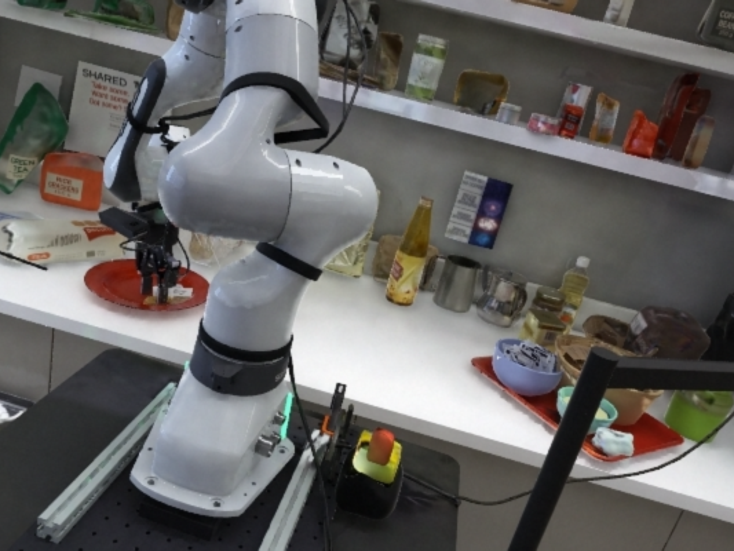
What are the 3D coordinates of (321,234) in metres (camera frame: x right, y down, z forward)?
(-0.051, -0.046, 0.719)

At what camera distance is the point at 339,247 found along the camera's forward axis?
0.748 m

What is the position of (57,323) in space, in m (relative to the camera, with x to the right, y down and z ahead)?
(-0.578, 0.089, 1.169)

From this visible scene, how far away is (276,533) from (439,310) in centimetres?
97.3

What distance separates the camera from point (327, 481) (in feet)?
2.801

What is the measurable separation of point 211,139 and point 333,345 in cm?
71.9

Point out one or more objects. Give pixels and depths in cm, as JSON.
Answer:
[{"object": "syrup bottle", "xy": [405, 265], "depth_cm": 156.0}, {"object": "steel pitcher", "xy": [455, 287], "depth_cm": 162.5}, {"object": "emergency stop button", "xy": [386, 452], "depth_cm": 79.5}]

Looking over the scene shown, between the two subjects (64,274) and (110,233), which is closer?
(64,274)

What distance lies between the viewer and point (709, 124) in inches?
54.04

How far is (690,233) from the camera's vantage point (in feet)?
5.348

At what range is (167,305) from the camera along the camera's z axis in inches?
49.90

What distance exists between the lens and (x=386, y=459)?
2.617 ft

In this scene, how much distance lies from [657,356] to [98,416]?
4.061 feet

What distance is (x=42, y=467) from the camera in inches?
30.32

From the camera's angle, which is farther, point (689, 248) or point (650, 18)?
point (689, 248)

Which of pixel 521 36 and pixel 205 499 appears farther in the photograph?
pixel 521 36

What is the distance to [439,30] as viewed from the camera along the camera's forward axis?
1.550 m

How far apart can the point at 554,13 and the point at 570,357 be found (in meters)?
0.715
